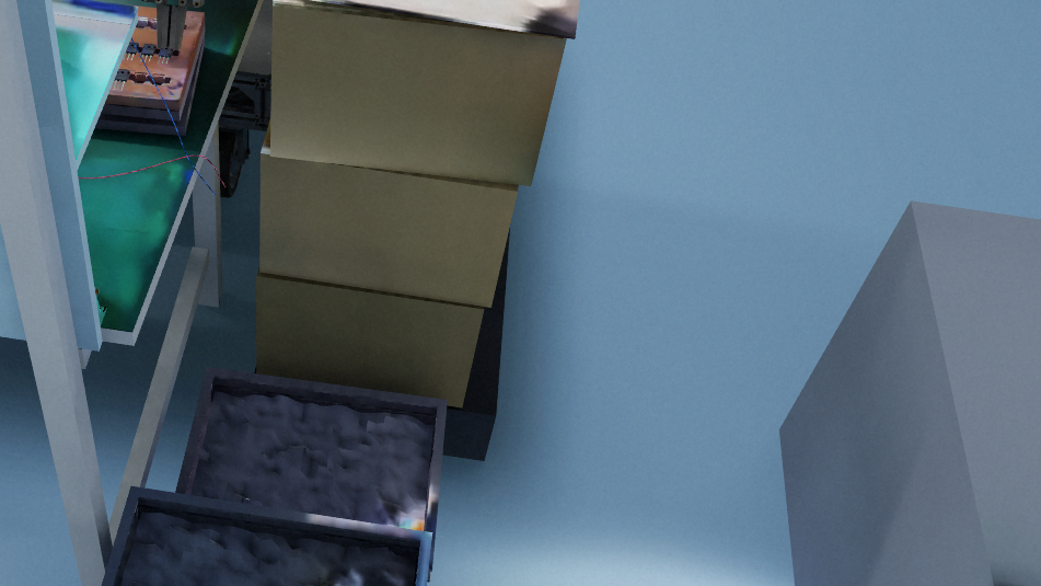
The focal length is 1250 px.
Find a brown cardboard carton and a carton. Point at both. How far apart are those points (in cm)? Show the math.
Brown cardboard carton: at (463, 82), depth ≈ 159.7 cm
Carton: at (424, 240), depth ≈ 181.7 cm
Difference across the image ≈ 20.9 cm
Depth difference = 181.7 − 159.7 = 22.0 cm
Total distance = √(difference across the image² + depth difference²) = √(20.9² + 22.0²) = 30.3 cm
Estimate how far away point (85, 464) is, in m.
1.584
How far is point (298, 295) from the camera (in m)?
1.940
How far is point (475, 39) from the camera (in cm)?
154.4
